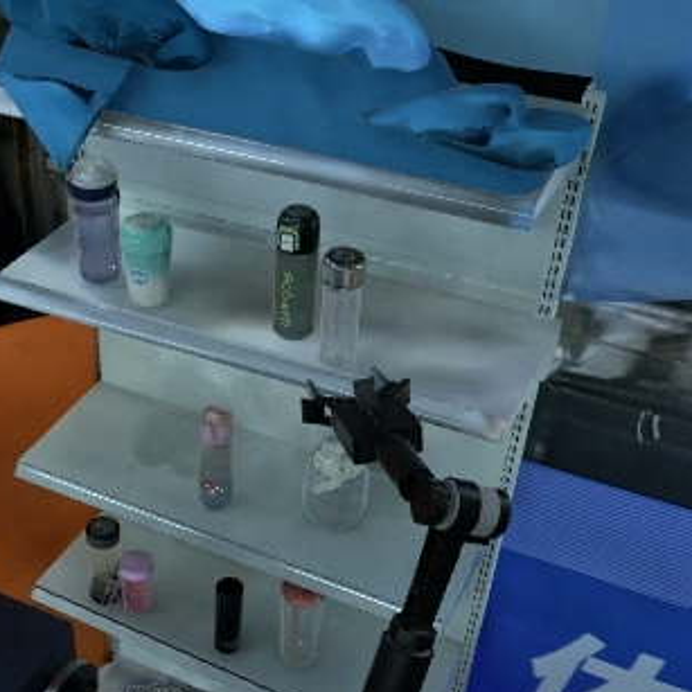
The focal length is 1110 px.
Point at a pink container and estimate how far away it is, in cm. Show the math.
Location: (140, 571)
Opposite edges: (134, 549), (134, 612)
Span in the image = 612 - 549 = 63 px
Real span ≈ 14.2 cm
Depth = focal length × real span / span in the image = 1110 × 14.2 / 63 = 250.2 cm
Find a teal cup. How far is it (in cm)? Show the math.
Location: (154, 255)
Opposite edges: (146, 211), (146, 305)
Span in the image = 305 - 211 = 94 px
Real span ≈ 16.0 cm
Depth = focal length × real span / span in the image = 1110 × 16.0 / 94 = 188.9 cm
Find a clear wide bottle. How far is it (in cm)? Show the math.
Location: (339, 508)
Opposite edges: (309, 462), (360, 513)
Span in the image = √((360 - 309)² + (513 - 462)²) = 72 px
Real span ≈ 13.5 cm
Depth = focal length × real span / span in the image = 1110 × 13.5 / 72 = 208.1 cm
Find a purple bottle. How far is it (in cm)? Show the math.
Location: (86, 188)
Opposite edges: (89, 155), (106, 283)
Span in the image = √((106 - 89)² + (283 - 155)²) = 129 px
Real span ≈ 22.6 cm
Depth = focal length × real span / span in the image = 1110 × 22.6 / 129 = 194.5 cm
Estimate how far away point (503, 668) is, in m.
2.412
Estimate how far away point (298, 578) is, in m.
2.002
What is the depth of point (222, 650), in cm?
231.1
